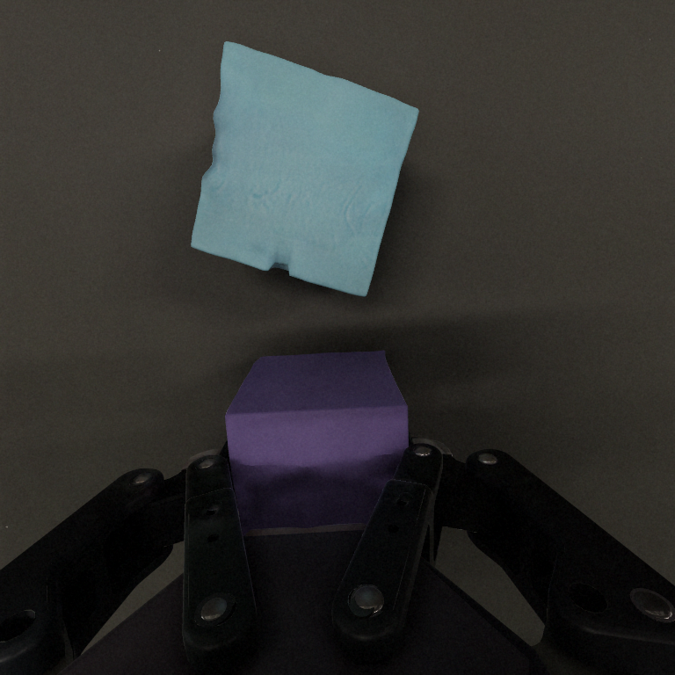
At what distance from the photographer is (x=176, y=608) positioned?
0.233ft

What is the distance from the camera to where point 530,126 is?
0.16m

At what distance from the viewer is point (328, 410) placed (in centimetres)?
11.5

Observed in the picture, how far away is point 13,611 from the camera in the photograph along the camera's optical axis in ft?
0.23

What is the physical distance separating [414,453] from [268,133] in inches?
4.18

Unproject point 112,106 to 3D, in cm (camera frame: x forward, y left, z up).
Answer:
(16.1, 9.8, 10.0)

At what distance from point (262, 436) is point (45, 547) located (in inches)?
2.22

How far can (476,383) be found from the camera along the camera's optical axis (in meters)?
0.19

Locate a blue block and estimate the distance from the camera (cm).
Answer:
[272, 191], 11.5 cm

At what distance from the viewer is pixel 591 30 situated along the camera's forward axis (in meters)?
0.15

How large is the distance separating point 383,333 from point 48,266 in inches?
6.50

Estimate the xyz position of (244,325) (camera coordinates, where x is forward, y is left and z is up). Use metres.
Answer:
(0.185, 0.046, 0.006)

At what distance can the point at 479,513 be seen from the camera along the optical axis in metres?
0.11

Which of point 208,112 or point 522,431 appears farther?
point 522,431

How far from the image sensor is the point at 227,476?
10.8 cm

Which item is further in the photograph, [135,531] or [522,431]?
[522,431]

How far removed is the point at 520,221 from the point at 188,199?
0.15 m

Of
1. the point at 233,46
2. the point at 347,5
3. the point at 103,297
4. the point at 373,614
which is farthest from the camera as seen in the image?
the point at 103,297
